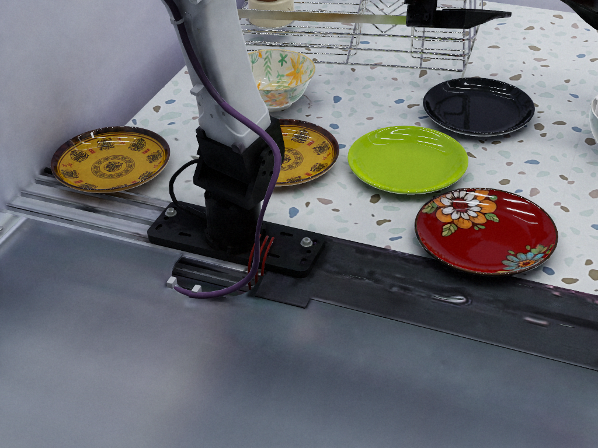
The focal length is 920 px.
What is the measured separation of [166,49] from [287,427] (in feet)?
2.508

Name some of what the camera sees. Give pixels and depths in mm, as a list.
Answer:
- black plate (469, 117): 1267 mm
- dish rack (298, 14): 1296 mm
- amber patterned plate (86, 154): 1215 mm
- green plate (435, 157): 1188 mm
- red flowered plate (507, 245): 1039 mm

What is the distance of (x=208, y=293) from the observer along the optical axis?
0.981 m

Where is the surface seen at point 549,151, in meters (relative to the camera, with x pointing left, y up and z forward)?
(-0.327, 0.095, 1.204)

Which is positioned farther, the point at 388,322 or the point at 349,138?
the point at 349,138

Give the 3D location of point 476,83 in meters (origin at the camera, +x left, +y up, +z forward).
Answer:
(-0.254, 0.201, 1.323)

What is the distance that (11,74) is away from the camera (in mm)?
1091

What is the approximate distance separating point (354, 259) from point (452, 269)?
0.358 ft

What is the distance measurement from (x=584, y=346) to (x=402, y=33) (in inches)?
28.34

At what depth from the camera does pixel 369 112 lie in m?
1.293

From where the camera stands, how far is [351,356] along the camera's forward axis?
0.912 meters

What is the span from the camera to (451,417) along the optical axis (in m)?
0.847

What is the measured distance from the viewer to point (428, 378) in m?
0.886

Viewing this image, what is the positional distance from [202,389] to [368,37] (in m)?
0.779

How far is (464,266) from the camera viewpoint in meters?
1.008

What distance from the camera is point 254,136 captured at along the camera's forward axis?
958 mm

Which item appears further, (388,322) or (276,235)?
(276,235)

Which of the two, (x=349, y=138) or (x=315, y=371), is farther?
(x=349, y=138)
